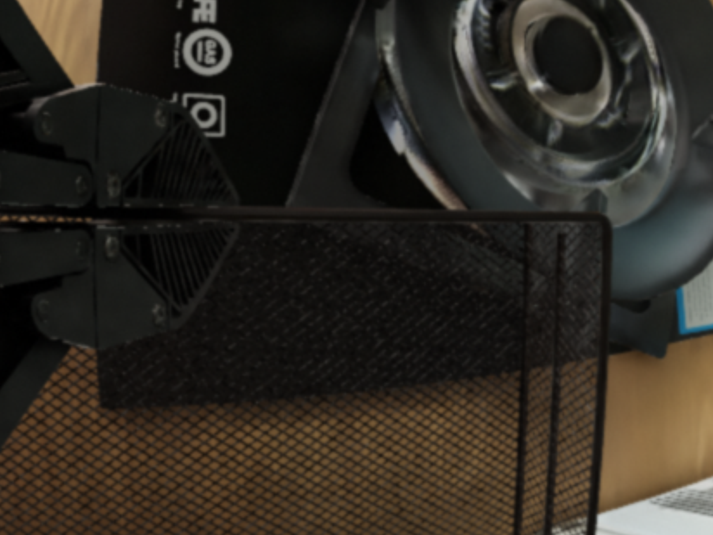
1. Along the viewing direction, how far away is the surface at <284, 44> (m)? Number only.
0.318
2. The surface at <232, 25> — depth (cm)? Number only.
31.0
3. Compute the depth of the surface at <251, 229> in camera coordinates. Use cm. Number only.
22.1
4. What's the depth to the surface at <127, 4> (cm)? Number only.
29.2
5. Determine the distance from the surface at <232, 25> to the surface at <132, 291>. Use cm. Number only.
20.1
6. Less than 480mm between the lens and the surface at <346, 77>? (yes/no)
yes
